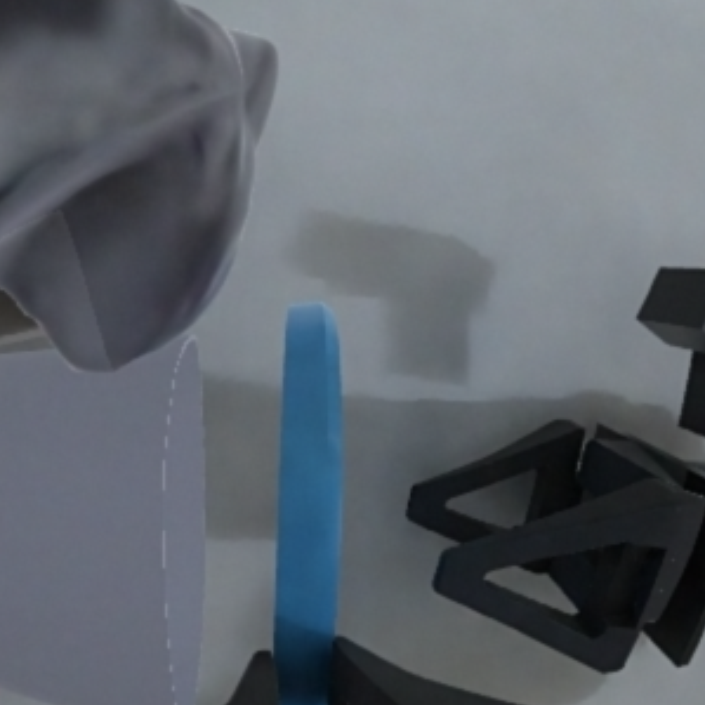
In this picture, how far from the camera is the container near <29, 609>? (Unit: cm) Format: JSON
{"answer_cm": 13}
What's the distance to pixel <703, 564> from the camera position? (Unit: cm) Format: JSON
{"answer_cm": 17}
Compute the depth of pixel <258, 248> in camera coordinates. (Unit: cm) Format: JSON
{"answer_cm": 24}
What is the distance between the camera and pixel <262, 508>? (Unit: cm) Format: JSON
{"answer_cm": 25}
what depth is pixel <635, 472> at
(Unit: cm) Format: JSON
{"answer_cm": 19}
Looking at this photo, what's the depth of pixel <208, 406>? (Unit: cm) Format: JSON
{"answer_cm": 24}
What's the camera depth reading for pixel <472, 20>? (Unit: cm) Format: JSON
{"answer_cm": 25}
